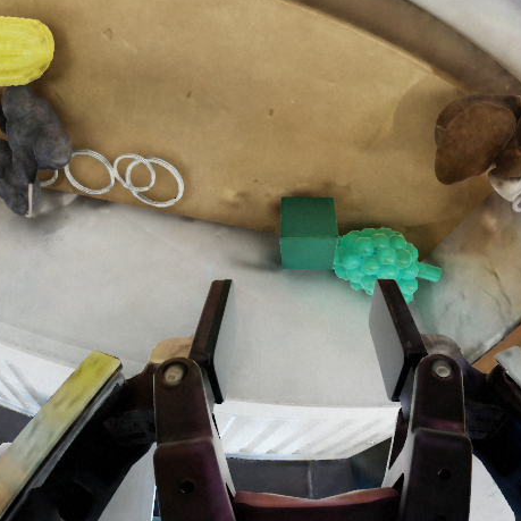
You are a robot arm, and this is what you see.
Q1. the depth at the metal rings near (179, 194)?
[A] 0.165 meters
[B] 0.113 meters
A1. [A] 0.165 meters

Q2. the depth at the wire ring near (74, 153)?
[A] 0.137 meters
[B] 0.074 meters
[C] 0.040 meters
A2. [A] 0.137 meters

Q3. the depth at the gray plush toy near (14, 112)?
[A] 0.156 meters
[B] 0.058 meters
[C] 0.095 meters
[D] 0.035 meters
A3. [C] 0.095 meters

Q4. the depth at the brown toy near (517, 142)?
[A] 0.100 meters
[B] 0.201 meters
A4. [A] 0.100 meters

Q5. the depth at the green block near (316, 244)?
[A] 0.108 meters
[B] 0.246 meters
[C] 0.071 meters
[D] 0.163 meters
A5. [D] 0.163 meters

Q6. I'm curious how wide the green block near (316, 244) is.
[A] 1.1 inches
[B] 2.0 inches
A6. [A] 1.1 inches

